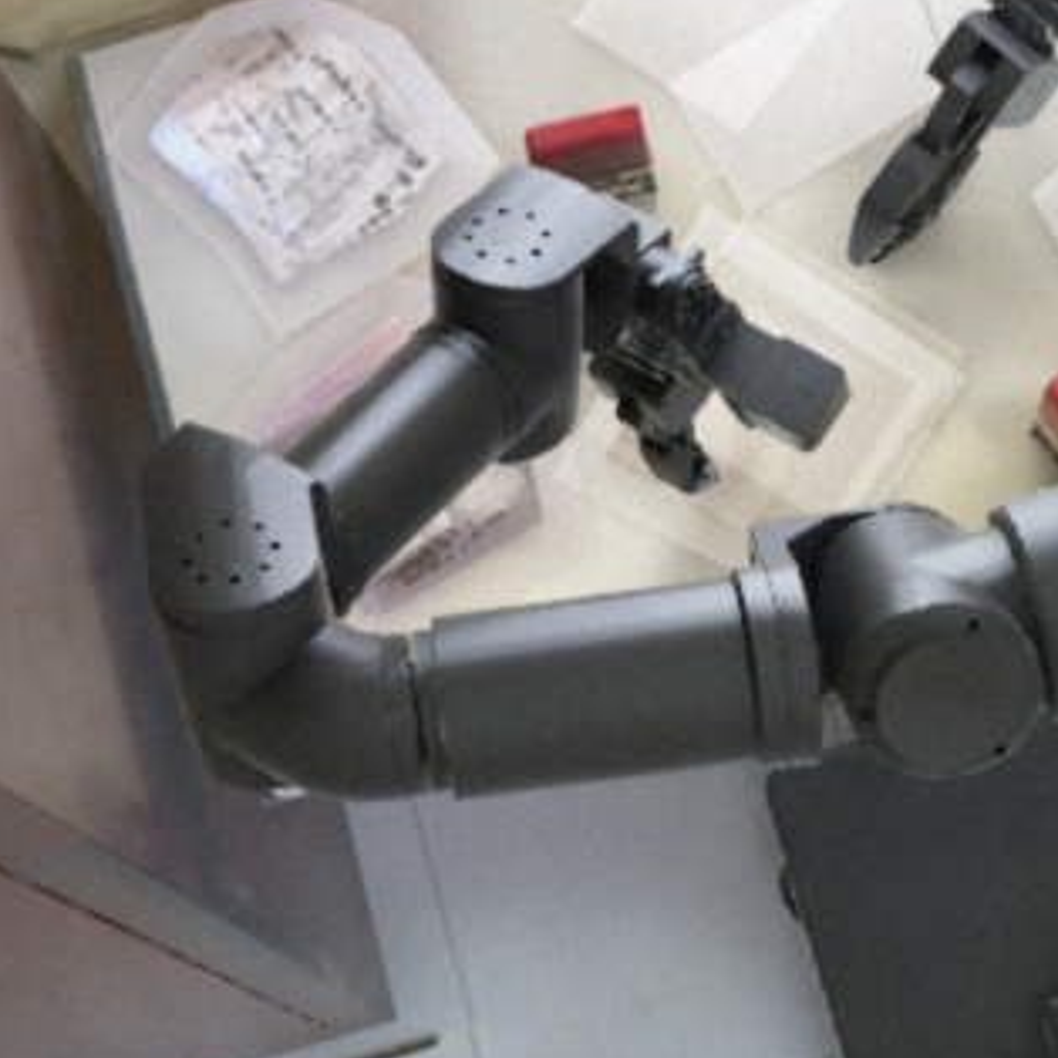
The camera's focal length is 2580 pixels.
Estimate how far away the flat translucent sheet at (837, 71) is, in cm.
171.0
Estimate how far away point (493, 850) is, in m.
2.482
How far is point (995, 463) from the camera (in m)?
1.624
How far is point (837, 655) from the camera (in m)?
1.141
